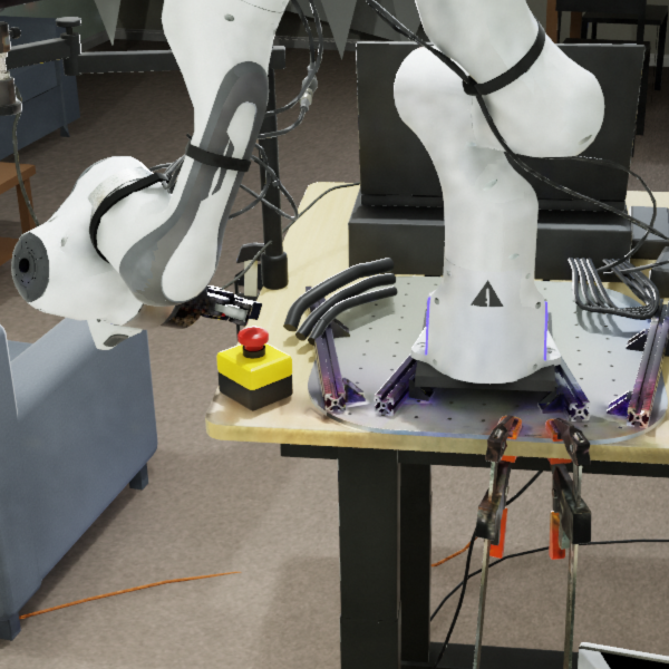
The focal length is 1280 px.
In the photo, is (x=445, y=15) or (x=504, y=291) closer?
(x=445, y=15)

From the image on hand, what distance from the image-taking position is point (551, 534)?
1561 millimetres

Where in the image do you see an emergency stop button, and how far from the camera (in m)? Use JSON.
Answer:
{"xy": [249, 386], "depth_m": 1.566}

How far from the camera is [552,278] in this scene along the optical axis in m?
1.93

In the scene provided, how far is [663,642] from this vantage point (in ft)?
9.27

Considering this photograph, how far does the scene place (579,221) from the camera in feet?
6.32

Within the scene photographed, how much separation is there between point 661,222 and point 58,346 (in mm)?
1496

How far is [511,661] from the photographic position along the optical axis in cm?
267.9

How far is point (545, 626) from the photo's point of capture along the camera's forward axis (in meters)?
2.89

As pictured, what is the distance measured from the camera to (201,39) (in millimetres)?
1198

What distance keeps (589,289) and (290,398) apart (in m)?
0.53

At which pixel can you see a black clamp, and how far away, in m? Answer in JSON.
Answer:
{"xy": [569, 515], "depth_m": 1.470}

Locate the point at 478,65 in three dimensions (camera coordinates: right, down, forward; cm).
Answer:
(15.4, -28.7, 136.8)

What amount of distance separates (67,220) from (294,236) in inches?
33.45

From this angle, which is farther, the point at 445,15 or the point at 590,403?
the point at 590,403

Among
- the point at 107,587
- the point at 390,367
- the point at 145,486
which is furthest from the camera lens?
the point at 145,486

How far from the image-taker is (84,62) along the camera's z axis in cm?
175.8

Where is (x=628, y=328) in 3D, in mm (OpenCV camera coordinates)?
(405, -8, 1768)

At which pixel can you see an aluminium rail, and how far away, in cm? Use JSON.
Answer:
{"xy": [642, 391], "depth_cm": 156.7}

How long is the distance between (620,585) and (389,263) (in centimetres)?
148.3
